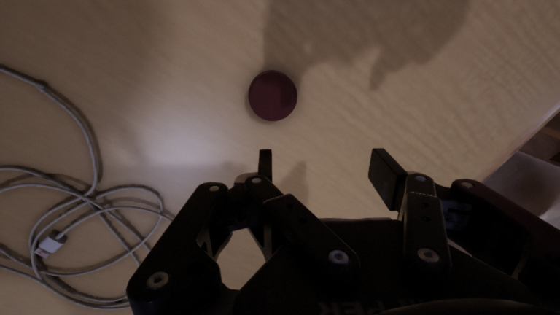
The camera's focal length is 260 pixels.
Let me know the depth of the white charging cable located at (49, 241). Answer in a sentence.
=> The white charging cable located at (49, 241) sits about 24.8 cm away.
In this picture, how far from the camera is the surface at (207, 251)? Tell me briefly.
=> 9.9 cm, roughly.
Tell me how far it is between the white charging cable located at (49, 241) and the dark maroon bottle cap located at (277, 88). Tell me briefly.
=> About 25.9 cm, straight-line.
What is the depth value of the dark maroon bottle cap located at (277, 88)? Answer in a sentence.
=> It's roughly 21.0 cm from the lens.
